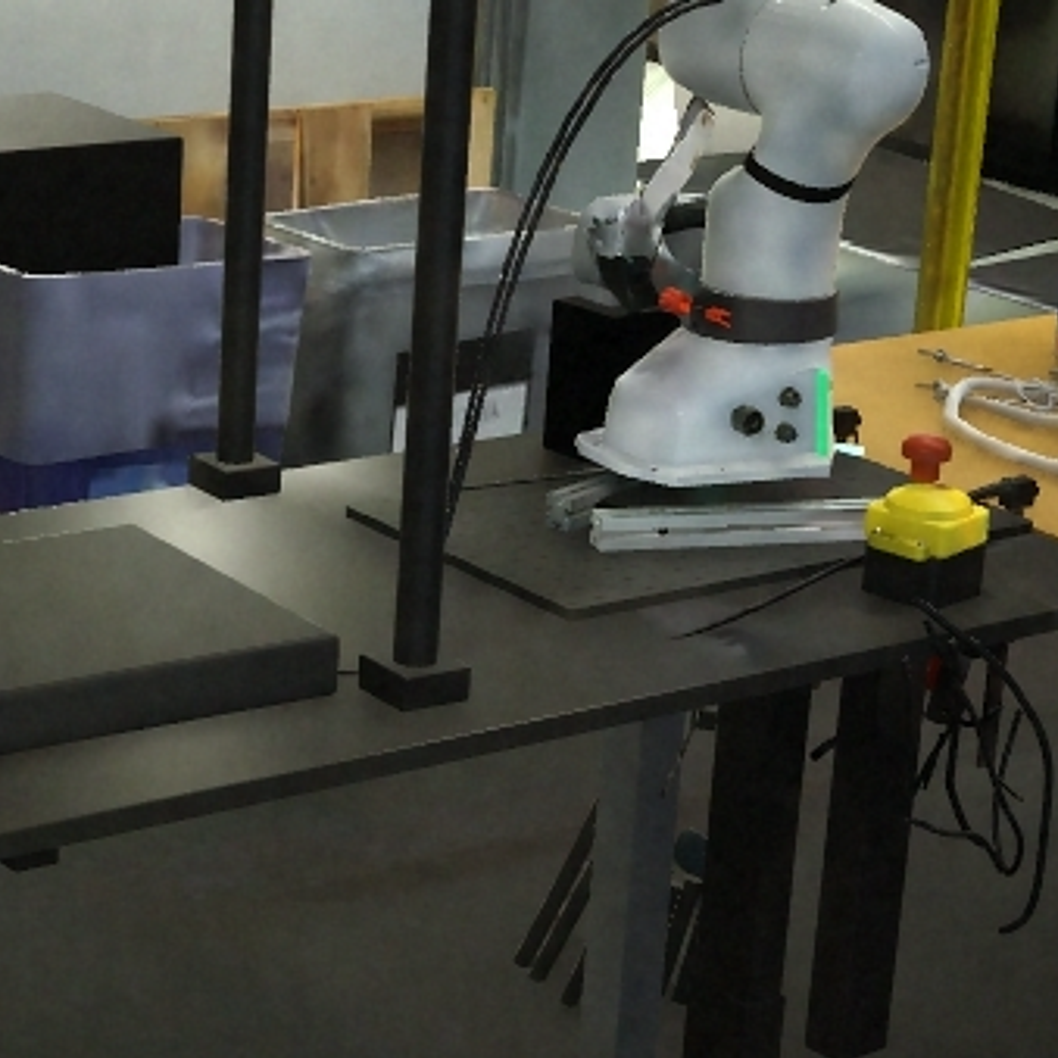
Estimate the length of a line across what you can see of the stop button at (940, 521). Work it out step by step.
Actual size ≈ 9.6 cm
Edge pixels: (865, 517), (989, 524)
Apparent size = √((989 - 865)² + (524 - 517)²) = 124 px
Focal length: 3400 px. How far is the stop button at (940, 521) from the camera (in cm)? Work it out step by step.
Depth = focal length × actual size / apparent size = 3400 × 9.6 / 124 = 263.2 cm
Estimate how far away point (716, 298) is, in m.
2.797
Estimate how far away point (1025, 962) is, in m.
4.466
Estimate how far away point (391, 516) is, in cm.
284.3
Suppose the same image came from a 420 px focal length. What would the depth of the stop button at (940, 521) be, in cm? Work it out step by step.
Depth = focal length × actual size / apparent size = 420 × 9.6 / 124 = 32.5 cm
